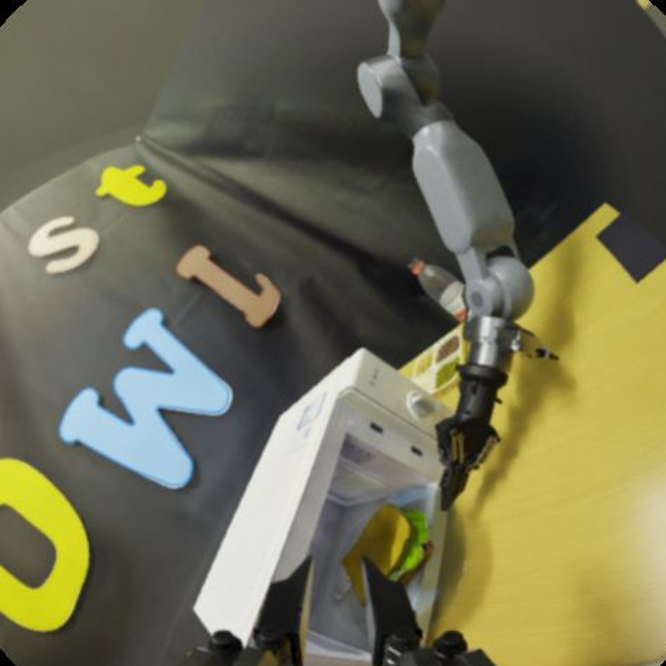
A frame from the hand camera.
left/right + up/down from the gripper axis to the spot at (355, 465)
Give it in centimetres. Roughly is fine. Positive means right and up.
3, -5
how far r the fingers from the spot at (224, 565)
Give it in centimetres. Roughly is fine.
37
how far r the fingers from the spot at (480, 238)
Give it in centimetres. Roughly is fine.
37
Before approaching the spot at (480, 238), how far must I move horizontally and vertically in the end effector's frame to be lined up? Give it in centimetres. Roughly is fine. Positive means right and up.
18, 25
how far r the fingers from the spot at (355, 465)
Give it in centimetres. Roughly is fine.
34
